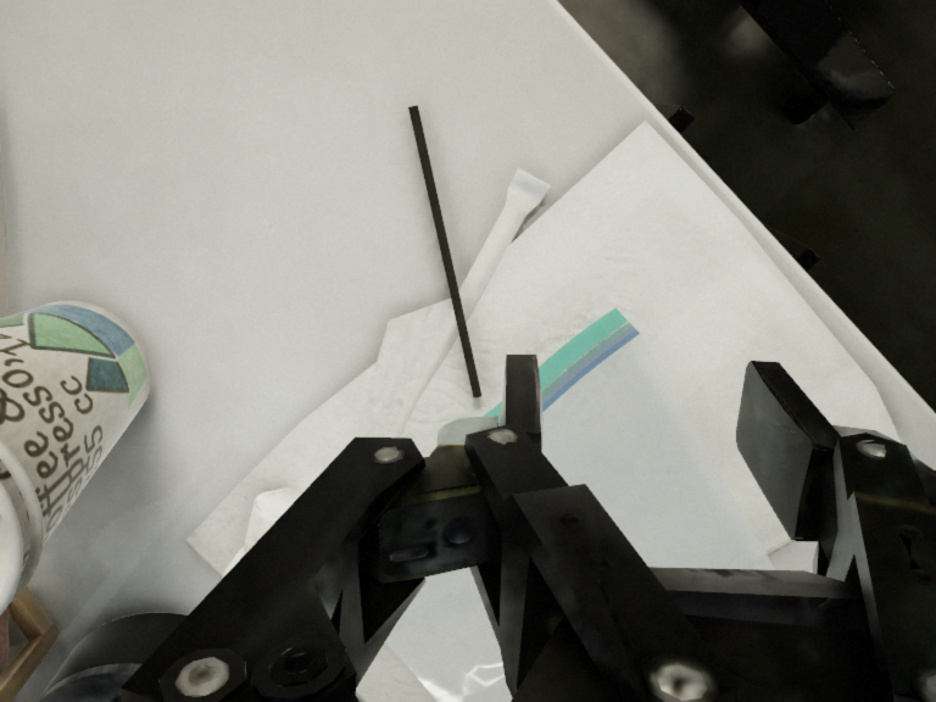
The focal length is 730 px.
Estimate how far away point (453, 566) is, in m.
0.122
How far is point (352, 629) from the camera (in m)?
0.105
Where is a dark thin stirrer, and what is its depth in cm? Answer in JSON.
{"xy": [452, 280], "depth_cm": 29.3}
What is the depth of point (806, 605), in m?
0.099
